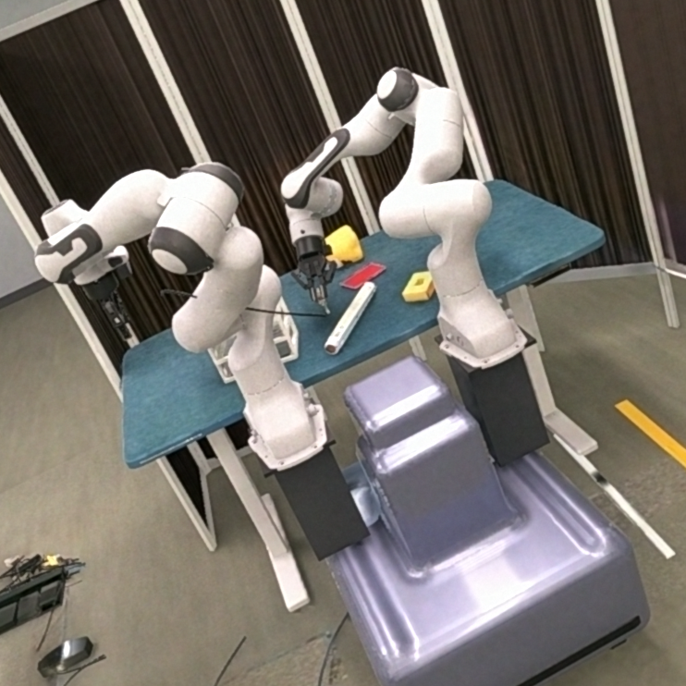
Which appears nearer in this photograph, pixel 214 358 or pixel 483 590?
pixel 483 590

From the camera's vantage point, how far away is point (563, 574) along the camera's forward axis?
171.0 cm

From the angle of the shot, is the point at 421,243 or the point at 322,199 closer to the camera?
the point at 322,199

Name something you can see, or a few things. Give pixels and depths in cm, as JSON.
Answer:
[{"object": "long white cylinder", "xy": [365, 294], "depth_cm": 223.7}, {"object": "dark electronic equipment", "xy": [21, 608], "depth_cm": 283.5}]

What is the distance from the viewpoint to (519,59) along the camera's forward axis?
2.503 m

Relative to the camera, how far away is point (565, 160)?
2.658 m

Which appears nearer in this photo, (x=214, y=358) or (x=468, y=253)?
(x=468, y=253)

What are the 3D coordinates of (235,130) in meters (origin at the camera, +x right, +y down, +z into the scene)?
(-0.370, -0.730, 2.715)

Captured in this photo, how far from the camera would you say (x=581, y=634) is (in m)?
1.765

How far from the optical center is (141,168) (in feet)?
8.798

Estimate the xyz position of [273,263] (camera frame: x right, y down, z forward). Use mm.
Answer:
(-255, -290, 2913)

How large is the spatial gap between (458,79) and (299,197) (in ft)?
2.769

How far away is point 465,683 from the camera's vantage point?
1717 millimetres

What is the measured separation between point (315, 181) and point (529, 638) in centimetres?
118.5

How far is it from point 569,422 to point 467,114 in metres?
1.064

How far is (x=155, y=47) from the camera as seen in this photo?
251.4 centimetres

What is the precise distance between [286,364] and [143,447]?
41.9cm

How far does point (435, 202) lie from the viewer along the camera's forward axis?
5.570 feet
